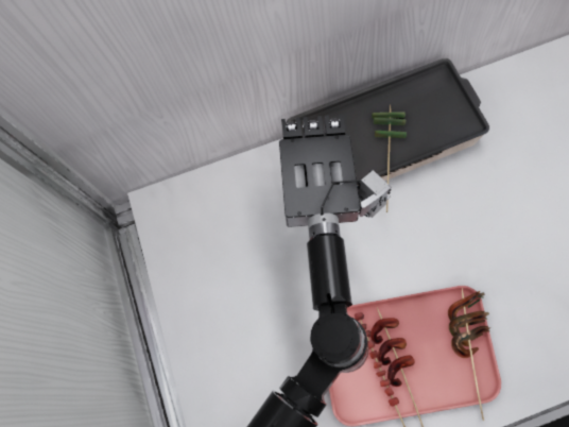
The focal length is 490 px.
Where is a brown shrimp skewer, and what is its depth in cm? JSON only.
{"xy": [459, 305], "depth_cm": 91.5}
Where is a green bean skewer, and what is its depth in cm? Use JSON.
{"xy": [378, 119], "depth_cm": 97.4}
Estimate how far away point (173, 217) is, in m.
1.019
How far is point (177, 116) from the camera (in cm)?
89.6
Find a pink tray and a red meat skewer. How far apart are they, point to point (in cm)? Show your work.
Pink tray: pixel (440, 379), depth ≈ 89.4 cm
Red meat skewer: pixel (386, 391), depth ≈ 87.9 cm
Gap across the image ≈ 10.0 cm
Depth gap = 89.4 - 87.9 = 1.5 cm
Total distance = √(gap across the image² + depth gap²) = √(10.0² + 1.5²) = 10.1 cm
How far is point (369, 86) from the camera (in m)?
0.999
